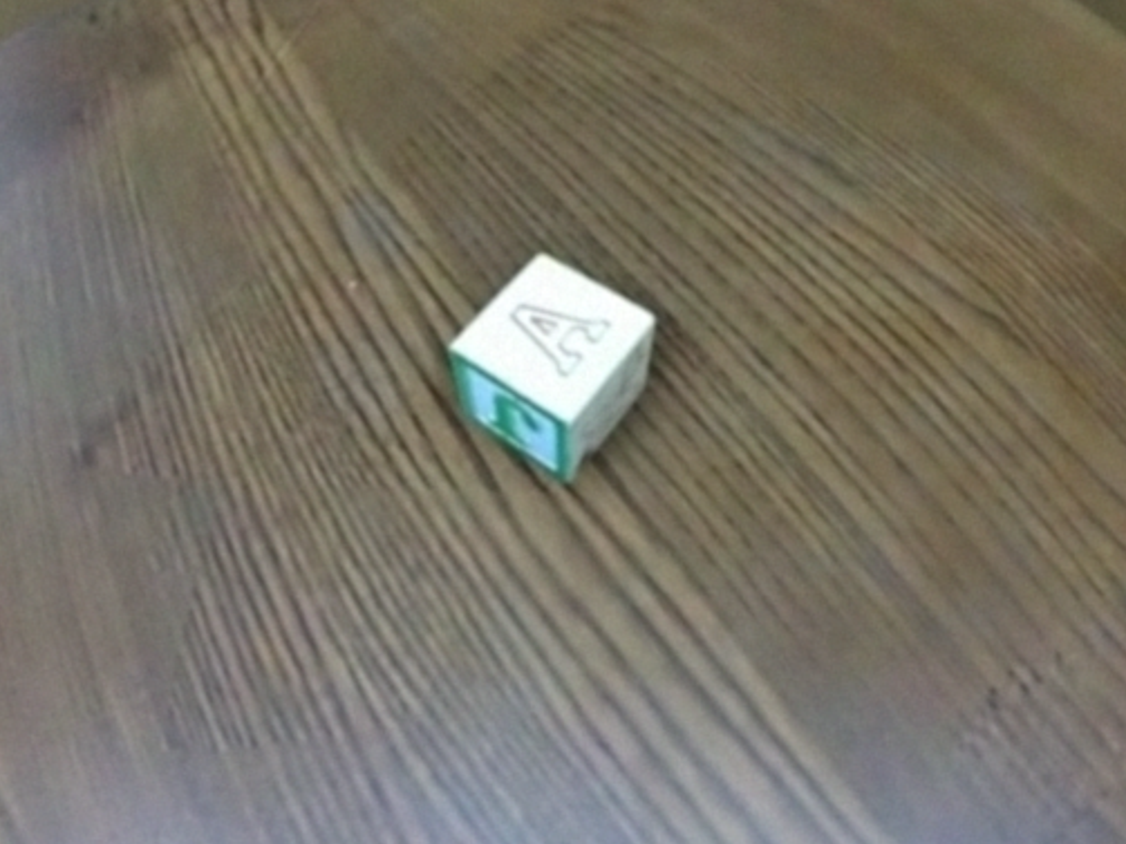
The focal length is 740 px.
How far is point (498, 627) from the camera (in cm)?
14.3
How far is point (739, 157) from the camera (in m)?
0.219
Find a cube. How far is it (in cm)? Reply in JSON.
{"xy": [571, 386], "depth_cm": 13.9}
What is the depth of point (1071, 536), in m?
0.154
